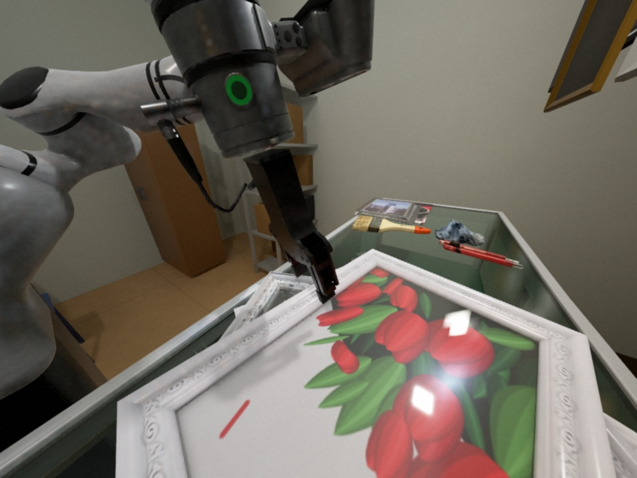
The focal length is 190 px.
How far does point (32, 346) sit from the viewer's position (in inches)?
9.38

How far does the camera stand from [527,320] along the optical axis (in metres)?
0.215

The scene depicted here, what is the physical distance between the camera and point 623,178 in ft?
3.555

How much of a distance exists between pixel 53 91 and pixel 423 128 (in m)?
1.843

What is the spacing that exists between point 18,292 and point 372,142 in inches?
77.45

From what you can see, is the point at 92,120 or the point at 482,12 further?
the point at 482,12

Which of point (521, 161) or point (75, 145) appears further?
point (521, 161)

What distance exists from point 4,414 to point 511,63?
7.718 feet

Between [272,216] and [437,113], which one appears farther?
[437,113]

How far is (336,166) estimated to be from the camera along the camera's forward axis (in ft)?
6.567

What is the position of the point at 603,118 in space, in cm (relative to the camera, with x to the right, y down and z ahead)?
(157.8, -66.6, 105.0)

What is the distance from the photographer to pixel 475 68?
4.066ft

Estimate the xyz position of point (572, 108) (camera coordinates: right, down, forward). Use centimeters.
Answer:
(146.3, -75.0, 109.3)

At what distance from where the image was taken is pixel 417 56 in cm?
136.9

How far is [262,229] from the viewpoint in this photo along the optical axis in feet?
6.408

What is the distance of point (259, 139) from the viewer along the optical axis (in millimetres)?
119

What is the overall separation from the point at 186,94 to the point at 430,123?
174.6 cm
